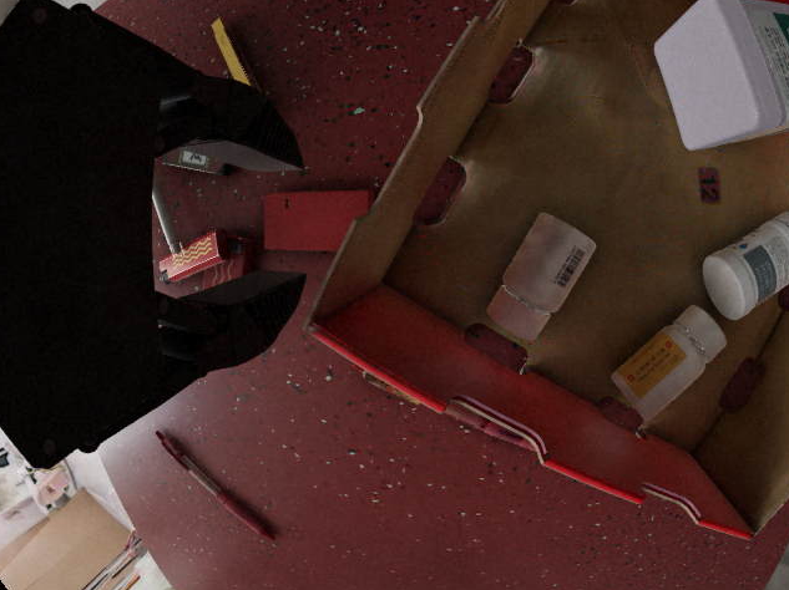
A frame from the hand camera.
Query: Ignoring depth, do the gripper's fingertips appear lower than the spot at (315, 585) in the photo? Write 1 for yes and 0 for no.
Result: 0
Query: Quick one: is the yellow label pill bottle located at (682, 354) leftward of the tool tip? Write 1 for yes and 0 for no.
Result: 0
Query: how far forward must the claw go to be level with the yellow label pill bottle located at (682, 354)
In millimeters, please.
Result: about 8 mm
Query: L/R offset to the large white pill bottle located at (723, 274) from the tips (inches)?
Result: right: 9.1 in
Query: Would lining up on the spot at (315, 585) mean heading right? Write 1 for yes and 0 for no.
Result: 0
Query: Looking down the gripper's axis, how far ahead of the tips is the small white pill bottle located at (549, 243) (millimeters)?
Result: about 10 mm
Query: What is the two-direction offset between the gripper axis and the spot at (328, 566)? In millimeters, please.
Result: left: 31 mm / down: 303 mm
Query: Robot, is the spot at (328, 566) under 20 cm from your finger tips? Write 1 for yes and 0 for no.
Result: 0
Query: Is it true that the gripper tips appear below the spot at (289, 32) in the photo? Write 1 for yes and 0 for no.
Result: 1
